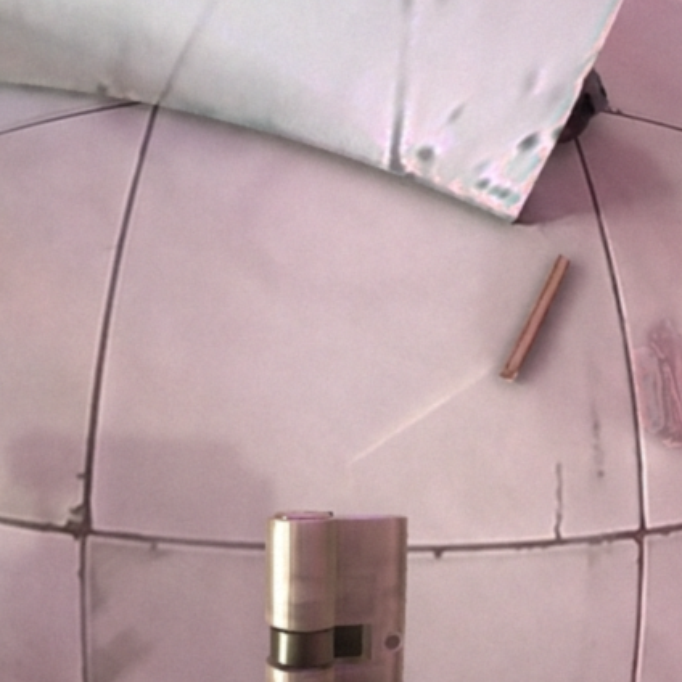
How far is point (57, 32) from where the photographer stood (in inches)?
10.37

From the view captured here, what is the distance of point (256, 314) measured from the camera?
26.4cm

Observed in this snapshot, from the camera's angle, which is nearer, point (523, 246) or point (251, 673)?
point (251, 673)

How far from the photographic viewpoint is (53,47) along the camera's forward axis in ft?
0.919

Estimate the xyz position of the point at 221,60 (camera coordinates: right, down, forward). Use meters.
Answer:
(-0.067, -0.164, 0.250)

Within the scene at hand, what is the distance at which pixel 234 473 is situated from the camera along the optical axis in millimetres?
236

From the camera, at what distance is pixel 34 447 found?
240mm

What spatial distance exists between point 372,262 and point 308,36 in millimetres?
128

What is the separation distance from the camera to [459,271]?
272mm

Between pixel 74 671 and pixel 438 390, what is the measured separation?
25.2cm

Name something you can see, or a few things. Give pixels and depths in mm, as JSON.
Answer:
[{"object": "small reddish-brown stick", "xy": [517, 353], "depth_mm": 246}, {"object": "lock cylinder", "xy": [324, 568], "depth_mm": 98}]

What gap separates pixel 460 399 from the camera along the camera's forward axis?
9.74 inches

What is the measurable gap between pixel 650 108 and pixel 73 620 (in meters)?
0.542

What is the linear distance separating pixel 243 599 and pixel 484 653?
0.124 metres

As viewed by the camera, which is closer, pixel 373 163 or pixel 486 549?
pixel 486 549

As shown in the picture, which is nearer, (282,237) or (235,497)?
(235,497)

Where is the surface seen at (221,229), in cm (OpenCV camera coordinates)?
(-7.0, -6.7, 28.3)

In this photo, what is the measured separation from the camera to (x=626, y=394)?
0.811ft
